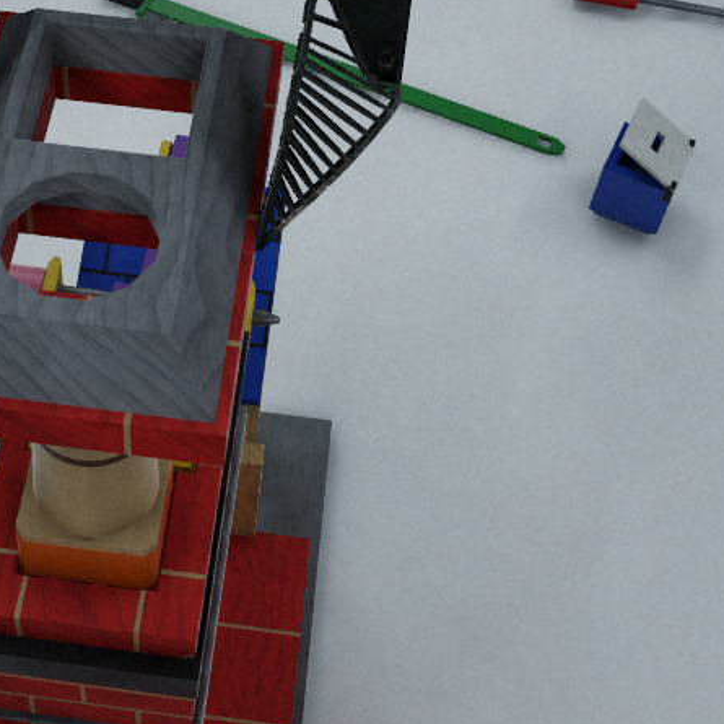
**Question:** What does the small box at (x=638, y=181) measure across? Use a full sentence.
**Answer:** The small box at (x=638, y=181) is roughly 4.3 centimetres across.

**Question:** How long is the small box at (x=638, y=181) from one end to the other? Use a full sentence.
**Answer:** In the real world, the longest dimension of the small box at (x=638, y=181) is about 6.7 centimetres.

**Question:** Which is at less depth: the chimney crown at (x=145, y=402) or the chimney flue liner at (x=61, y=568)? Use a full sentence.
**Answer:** Between the chimney crown at (x=145, y=402) and the chimney flue liner at (x=61, y=568), the lens is nearest to the chimney crown.

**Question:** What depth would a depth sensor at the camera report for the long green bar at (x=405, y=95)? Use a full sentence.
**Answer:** The range from the camera to the long green bar at (x=405, y=95) is 93.8 centimetres.

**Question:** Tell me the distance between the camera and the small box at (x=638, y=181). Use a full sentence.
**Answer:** The small box at (x=638, y=181) lies at roughly 84.8 centimetres from the camera.

